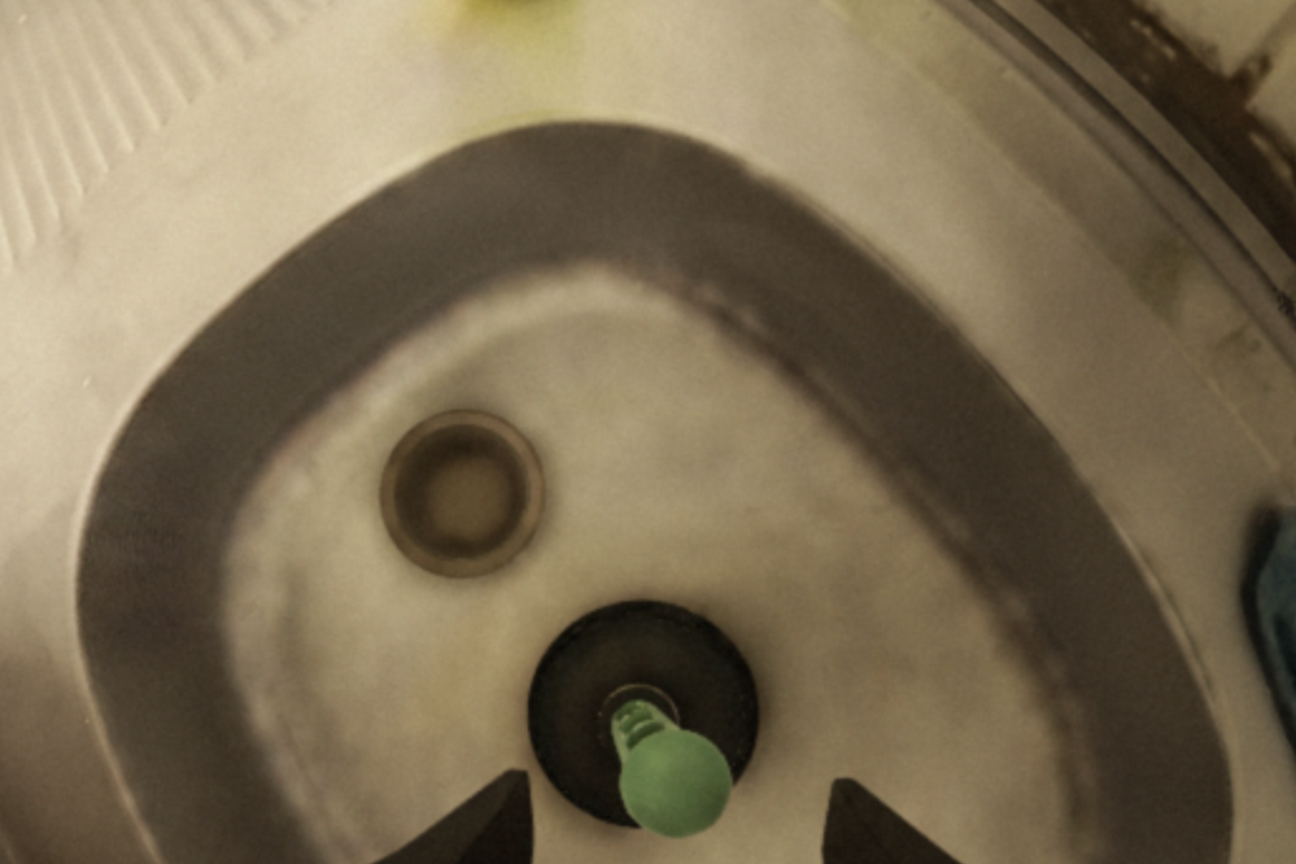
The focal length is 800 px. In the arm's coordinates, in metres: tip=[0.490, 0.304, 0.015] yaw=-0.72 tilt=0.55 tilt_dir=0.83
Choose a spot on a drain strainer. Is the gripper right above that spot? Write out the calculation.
Drain strainer: at (445, 521)
Going straight down, the gripper lands at: (676, 778)
Offset right in the picture ~ -0.097 m
Offset up in the picture ~ 0.077 m
Picture right, in the arm's axes = (cos(yaw), sin(yaw)) = (cos(-0.72), sin(-0.72)) = (0.752, -0.659)
Picture up, in the arm's axes = (-sin(yaw), cos(yaw)) = (0.659, 0.752)
Move = offset right * picture right + offset up * picture up = -0.097 * (0.752, -0.659) + 0.077 * (0.659, 0.752) = (-0.022, 0.122) m
Goal = tip + move = (0.490, 0.304) + (-0.022, 0.122) = (0.468, 0.426) m
Length of the move = sqrt((-0.022)**2 + 0.122**2) = 0.124 m
Lined up (within 0.02 m)? 0.124 >= 0.02, so no
